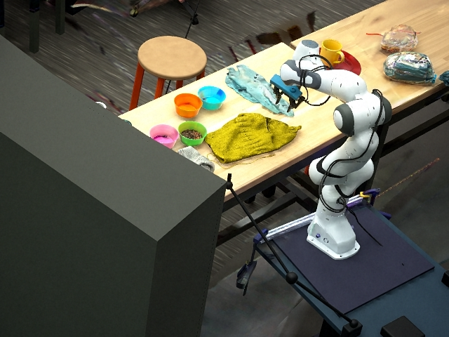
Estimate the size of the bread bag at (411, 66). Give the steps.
Actual span ~ 22.5 cm
Edge pixels: (383, 63), (434, 70)
Span in the image = sqrt((434 - 383)**2 + (70 - 63)**2) = 51 px
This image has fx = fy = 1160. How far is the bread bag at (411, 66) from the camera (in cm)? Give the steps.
Depth = focal length * actual span / span in the image = 1160 * 22.5 / 51 = 511.8 cm
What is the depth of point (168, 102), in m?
4.825
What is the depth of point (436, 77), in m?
5.243
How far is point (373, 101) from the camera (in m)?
4.158
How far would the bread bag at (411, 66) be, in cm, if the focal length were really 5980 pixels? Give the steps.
Depth = focal length * actual span / span in the image = 5980 * 22.5 / 51 = 2638.2 cm
